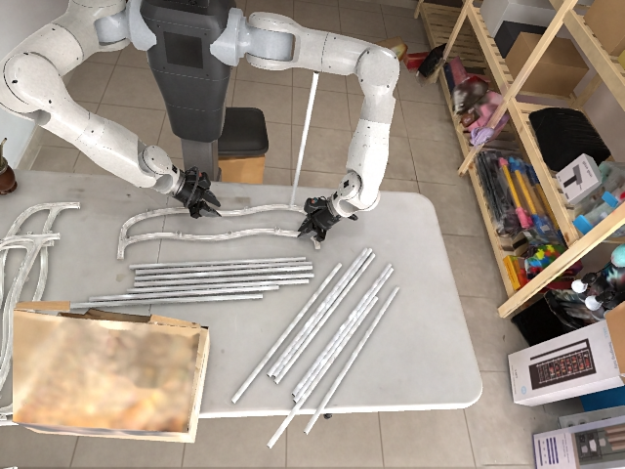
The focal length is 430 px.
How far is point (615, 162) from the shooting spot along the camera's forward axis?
5.517 feet

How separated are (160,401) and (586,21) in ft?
6.789

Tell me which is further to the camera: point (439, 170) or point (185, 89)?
point (439, 170)

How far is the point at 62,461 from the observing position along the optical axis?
1.493 meters

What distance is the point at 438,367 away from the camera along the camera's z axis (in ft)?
3.790

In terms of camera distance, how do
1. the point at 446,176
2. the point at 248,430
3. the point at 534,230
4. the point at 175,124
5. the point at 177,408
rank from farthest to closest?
the point at 446,176 > the point at 534,230 > the point at 248,430 > the point at 175,124 > the point at 177,408

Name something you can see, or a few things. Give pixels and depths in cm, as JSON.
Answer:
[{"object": "white side support", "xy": [149, 213], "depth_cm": 126.9}, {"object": "white pole", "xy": [154, 272], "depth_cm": 117.4}, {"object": "box", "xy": [74, 355], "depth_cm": 79.7}]

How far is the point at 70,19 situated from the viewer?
0.923 m

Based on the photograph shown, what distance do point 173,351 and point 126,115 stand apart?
2071 millimetres

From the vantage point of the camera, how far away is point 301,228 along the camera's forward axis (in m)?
1.314

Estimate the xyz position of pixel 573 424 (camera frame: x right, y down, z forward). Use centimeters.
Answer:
(108.2, 78.7, 176.7)

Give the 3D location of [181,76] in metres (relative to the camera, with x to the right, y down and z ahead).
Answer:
(-0.336, -0.403, 1.091)

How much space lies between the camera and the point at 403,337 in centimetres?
118.9

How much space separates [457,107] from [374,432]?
199.4 centimetres

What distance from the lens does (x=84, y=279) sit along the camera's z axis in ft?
3.741

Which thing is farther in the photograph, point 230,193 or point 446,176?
point 446,176

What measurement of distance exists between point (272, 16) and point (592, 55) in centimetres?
133.2

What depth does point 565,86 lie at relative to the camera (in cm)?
220.3
